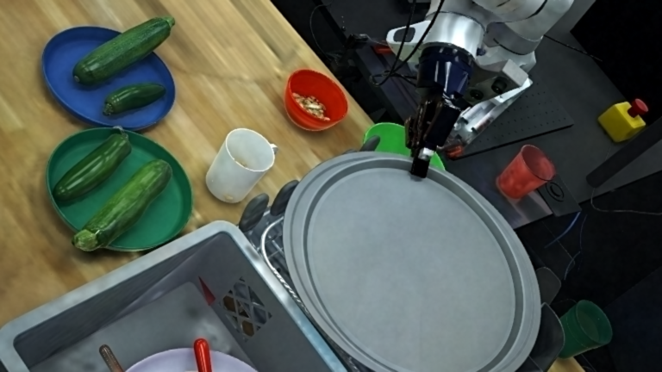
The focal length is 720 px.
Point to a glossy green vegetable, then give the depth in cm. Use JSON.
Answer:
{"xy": [118, 96], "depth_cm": 97.5}

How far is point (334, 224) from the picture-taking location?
88.9 centimetres

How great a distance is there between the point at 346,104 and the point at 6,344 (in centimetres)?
68.8

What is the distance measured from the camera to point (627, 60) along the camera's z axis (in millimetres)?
1816

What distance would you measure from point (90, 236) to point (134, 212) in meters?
0.070

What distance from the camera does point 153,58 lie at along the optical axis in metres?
1.080

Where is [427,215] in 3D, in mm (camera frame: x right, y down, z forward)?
(129, 40, 962)

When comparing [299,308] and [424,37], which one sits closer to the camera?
[299,308]

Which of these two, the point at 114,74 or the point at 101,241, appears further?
the point at 114,74

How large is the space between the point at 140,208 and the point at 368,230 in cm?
28.1

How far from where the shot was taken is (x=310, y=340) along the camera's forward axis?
2.630ft

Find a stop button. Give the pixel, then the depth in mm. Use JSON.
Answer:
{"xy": [618, 127], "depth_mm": 1668}

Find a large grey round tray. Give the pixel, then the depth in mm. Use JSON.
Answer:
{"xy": [440, 281], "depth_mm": 909}

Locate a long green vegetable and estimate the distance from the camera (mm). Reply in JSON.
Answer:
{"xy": [109, 62], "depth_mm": 994}

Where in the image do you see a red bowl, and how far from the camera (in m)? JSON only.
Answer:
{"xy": [333, 95], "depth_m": 1.208}

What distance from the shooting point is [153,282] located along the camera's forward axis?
0.802 meters

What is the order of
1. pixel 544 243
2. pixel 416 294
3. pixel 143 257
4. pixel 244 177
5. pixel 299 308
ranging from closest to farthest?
1. pixel 143 257
2. pixel 299 308
3. pixel 416 294
4. pixel 244 177
5. pixel 544 243

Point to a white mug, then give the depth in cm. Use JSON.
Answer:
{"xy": [245, 140], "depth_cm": 100.9}

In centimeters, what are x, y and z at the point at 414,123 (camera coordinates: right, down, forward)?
(11.7, -8.8, 101.6)

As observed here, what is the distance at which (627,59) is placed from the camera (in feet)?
5.955

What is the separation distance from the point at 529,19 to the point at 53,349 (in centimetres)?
93.0

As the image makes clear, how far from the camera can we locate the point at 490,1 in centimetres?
94.5

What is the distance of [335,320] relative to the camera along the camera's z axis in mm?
815
